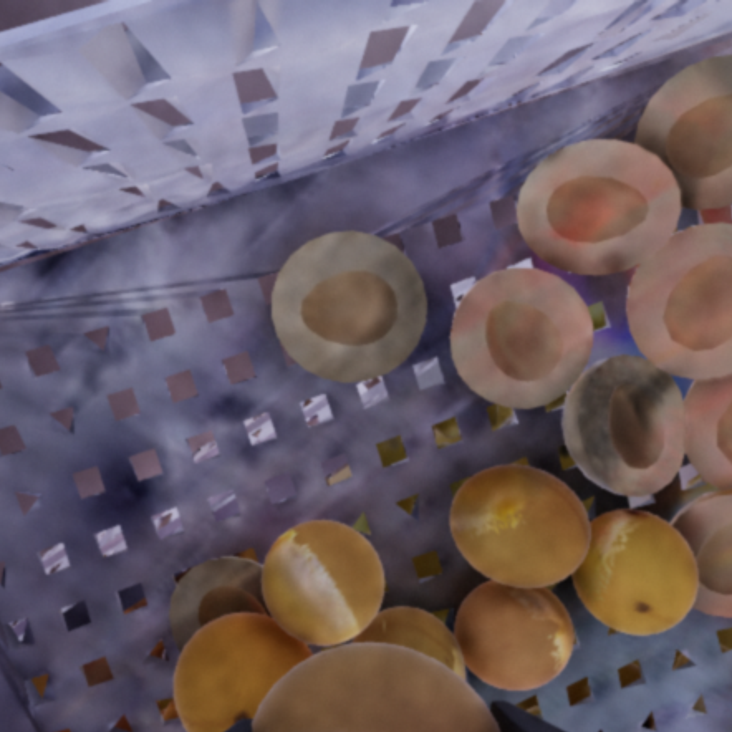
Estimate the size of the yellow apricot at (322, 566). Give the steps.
Physical span ~ 3.7 cm
Edge pixels: (322, 520), (322, 645)
Span in pixels = 645 - 520 = 125 px
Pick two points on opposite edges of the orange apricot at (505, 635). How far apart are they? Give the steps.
Physical span ~ 3.8 cm
Edge pixels: (454, 629), (572, 644)
Span in pixels = sqrt((572 - 454)**2 + (644 - 629)**2) = 119 px
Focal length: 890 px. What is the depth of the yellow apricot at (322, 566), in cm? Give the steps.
Depth = focal length * physical span / span in pixels = 890 * 3.7 / 125 = 26.3 cm
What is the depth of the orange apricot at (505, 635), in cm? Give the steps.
Depth = focal length * physical span / span in pixels = 890 * 3.8 / 119 = 28.4 cm
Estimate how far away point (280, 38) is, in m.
0.12
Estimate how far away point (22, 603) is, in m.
0.30
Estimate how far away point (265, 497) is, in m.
0.30
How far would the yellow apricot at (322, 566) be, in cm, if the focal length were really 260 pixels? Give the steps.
Depth = focal length * physical span / span in pixels = 260 * 3.7 / 125 = 7.7 cm
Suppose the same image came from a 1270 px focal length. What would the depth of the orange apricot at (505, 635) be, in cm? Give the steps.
Depth = focal length * physical span / span in pixels = 1270 * 3.8 / 119 = 40.6 cm
